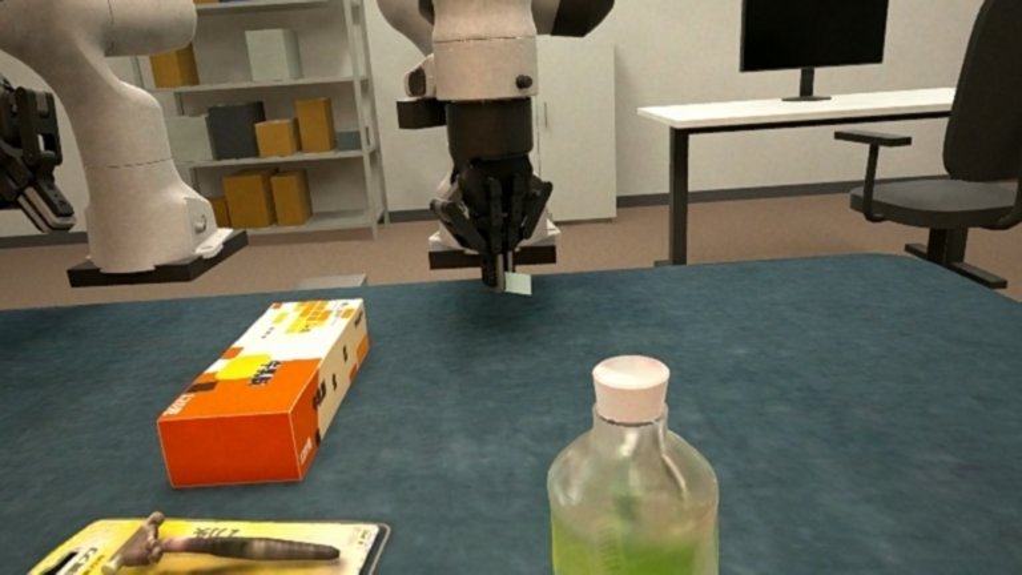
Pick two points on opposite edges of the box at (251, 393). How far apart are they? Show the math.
Real span ≈ 13.8 cm
Edges: (177, 398), (348, 388)
Span in the image = √((348 - 177)² + (398 - 388)²) = 171 px
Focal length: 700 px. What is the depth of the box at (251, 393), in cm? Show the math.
Distance = focal length · real span / span in the image = 700 · 13.8 / 171 = 56.5 cm
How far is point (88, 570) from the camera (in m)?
0.387
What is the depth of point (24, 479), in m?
0.490
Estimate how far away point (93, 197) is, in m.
0.934
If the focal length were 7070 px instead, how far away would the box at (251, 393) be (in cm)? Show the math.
Distance = focal length · real span / span in the image = 7070 · 13.8 / 171 = 570.6 cm
